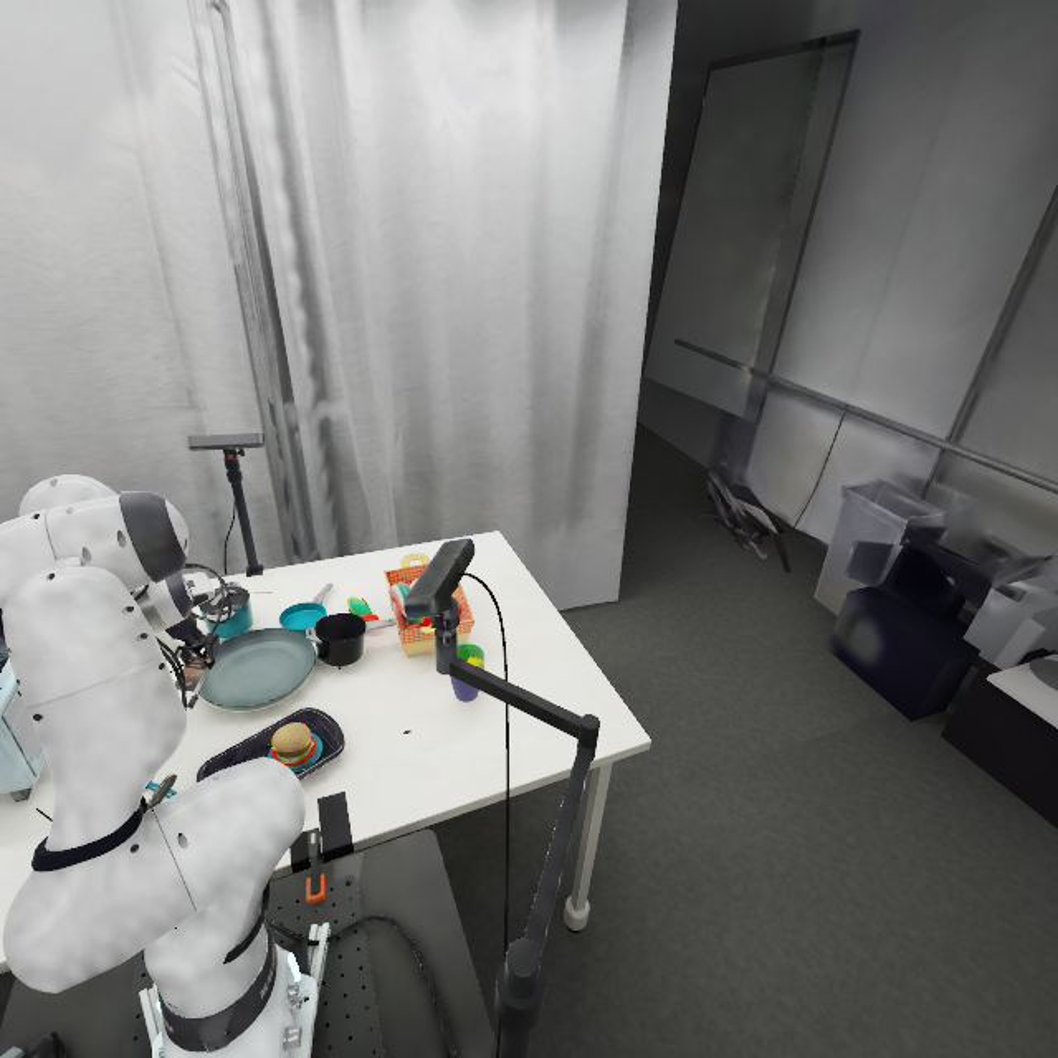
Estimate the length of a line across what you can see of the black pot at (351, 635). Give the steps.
Physical size ≈ 15.0 cm
Edge pixels: (316, 652), (376, 620)
Apparent size = √((376 − 316)² + (652 − 620)²) = 68 px
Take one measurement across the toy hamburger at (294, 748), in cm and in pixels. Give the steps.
Physical size ≈ 7.8 cm
Edge pixels: (281, 728), (304, 762)
Apparent size = √((304 − 281)² + (762 − 728)²) = 41 px
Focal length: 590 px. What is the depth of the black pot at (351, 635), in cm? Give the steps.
Distance from the camera = focal length × physical size ÷ apparent size = 590 × 15.0 ÷ 68 = 130.1 cm
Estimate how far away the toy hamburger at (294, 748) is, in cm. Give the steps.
Distance from the camera = focal length × physical size ÷ apparent size = 590 × 7.8 ÷ 41 = 112.2 cm
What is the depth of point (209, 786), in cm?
59.2
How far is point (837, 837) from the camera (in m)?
1.908
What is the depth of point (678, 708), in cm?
234.8
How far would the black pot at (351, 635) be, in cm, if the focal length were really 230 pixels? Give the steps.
Distance from the camera = focal length × physical size ÷ apparent size = 230 × 15.0 ÷ 68 = 50.7 cm
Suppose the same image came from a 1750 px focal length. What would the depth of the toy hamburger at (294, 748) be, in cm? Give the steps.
Distance from the camera = focal length × physical size ÷ apparent size = 1750 × 7.8 ÷ 41 = 332.9 cm
